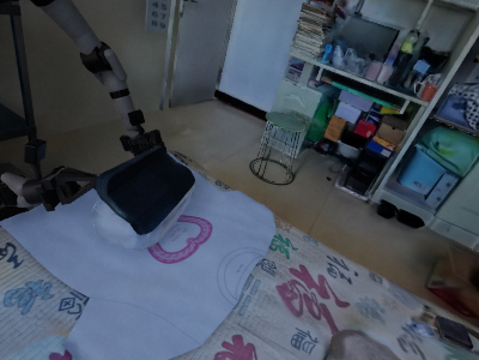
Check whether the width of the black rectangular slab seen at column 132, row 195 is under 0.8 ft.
yes
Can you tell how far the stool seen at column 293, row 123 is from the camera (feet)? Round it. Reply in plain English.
Estimated at 6 ft.
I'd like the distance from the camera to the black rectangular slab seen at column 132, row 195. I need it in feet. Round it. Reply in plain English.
Around 2 ft.
